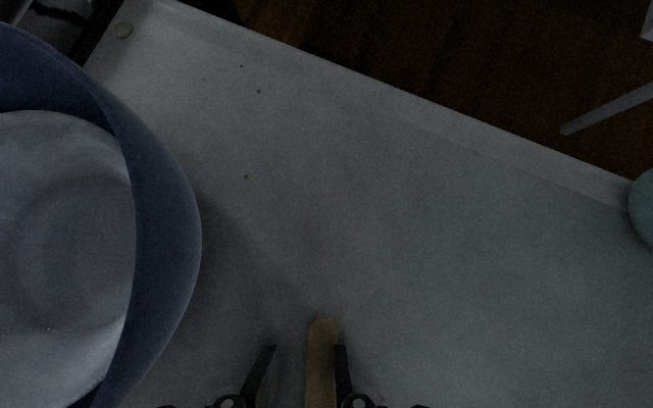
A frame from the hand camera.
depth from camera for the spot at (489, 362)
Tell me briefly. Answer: It's roughly 121 mm from the lens.
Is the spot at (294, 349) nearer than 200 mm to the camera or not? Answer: Yes.
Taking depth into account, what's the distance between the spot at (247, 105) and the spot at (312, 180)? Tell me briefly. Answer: It's about 66 mm.
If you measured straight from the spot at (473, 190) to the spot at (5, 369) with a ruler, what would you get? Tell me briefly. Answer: 257 mm or so.
